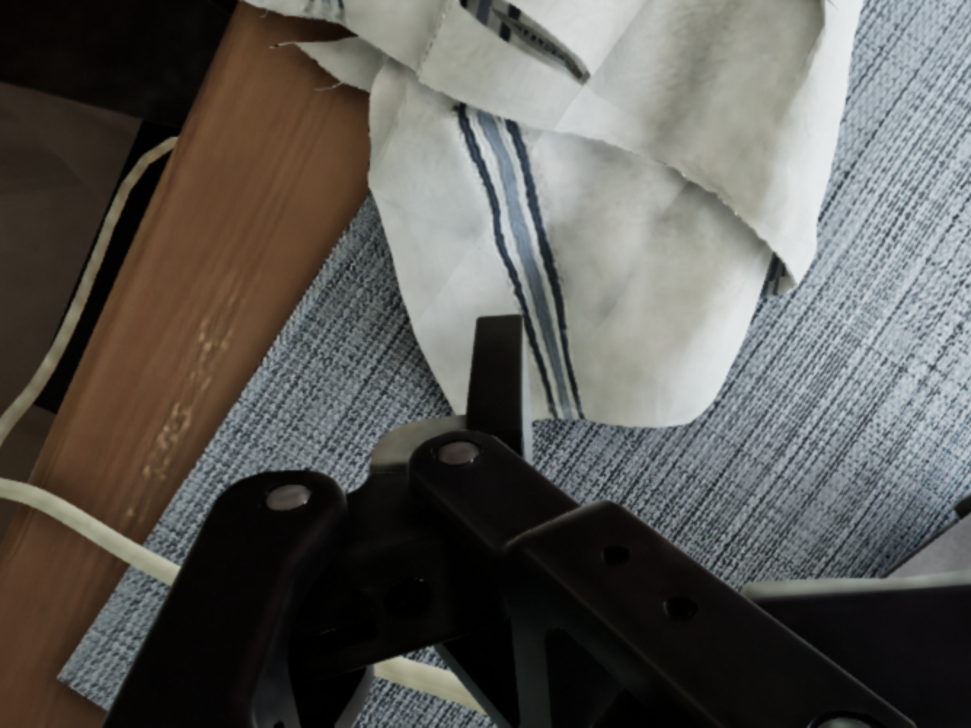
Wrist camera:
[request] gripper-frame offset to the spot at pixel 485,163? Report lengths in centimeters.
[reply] The TCP reaches the spot at pixel 485,163 after a tool-frame translation of 4.9 centimeters to the left, 1.6 centimeters down and 15.2 centimeters forward.
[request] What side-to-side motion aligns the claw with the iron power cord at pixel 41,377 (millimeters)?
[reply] Close to 244 millimeters to the left.
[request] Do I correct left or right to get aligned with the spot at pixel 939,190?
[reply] Pretty sure it's right.
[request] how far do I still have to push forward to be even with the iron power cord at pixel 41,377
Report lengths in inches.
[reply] 9.6 inches more.
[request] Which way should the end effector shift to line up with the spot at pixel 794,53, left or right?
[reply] The spot at pixel 794,53? right.
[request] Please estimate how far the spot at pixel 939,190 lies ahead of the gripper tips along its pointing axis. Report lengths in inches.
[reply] 7.4 inches forward.
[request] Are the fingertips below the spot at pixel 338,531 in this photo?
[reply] No.
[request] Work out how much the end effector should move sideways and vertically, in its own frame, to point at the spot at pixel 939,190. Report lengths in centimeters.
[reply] To line the gripper up with the spot at pixel 939,190 in its own frame, it should move 10.6 centimeters to the right and 3.7 centimeters down.
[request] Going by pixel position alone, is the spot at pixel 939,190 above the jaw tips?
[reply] Yes.
